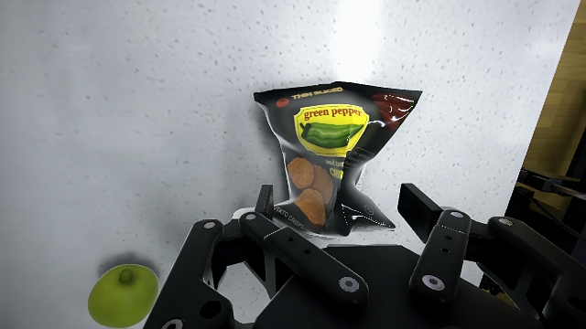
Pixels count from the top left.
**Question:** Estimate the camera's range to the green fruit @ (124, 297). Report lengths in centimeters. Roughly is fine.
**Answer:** Around 22 cm.

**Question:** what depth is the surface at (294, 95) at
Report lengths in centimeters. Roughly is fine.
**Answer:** Approximately 19 cm.

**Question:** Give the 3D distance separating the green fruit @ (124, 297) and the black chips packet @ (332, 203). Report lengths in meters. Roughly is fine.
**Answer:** Roughly 0.21 m in a straight line.

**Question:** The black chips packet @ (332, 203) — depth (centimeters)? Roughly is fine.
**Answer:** That's 17 cm.

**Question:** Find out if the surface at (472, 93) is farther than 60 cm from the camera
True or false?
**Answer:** False.

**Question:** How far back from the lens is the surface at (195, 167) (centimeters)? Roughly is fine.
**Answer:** About 23 cm from the camera.

